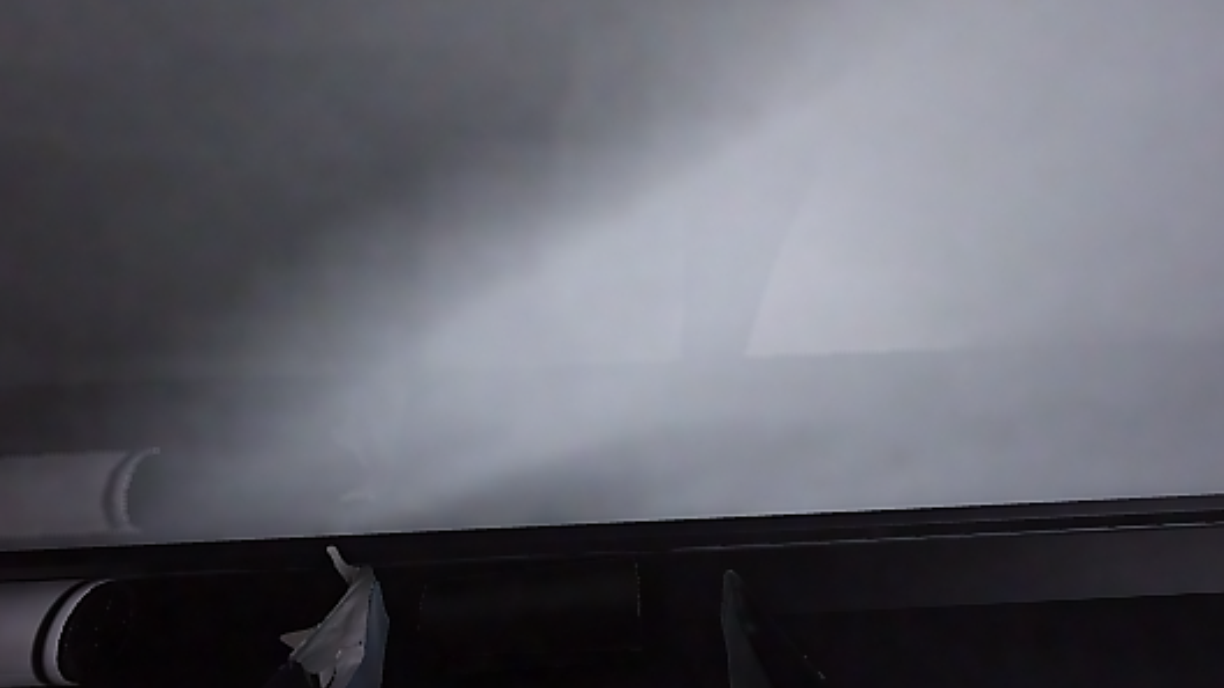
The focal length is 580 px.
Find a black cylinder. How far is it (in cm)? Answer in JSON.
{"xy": [483, 612], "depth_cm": 9.6}
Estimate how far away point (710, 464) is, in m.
0.080
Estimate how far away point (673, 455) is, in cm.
7.7
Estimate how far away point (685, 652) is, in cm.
10.2
